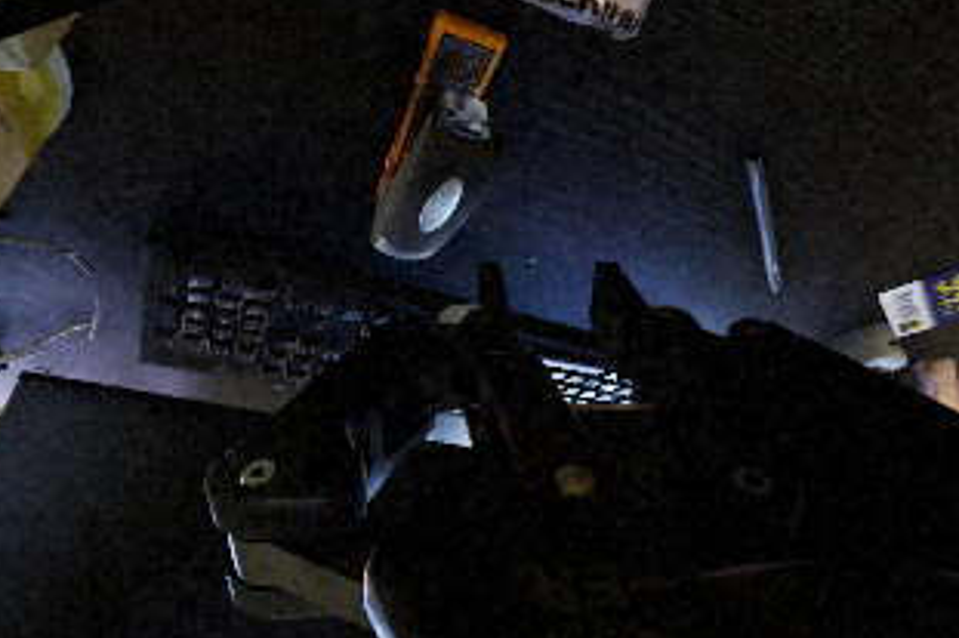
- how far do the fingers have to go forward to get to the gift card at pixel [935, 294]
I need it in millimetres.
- 217 mm.
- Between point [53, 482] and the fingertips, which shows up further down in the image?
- Point [53, 482].
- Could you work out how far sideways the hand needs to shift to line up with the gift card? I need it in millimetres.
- 358 mm right.
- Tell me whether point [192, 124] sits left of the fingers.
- Yes.
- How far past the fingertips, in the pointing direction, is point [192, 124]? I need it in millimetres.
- 140 mm.
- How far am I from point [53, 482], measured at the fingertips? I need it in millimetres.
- 327 mm.
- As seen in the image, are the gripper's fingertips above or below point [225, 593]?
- Above.
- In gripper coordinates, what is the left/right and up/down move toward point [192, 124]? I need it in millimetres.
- 170 mm left / 35 mm up.
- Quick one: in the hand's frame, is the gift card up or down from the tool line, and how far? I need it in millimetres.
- 110 mm down.
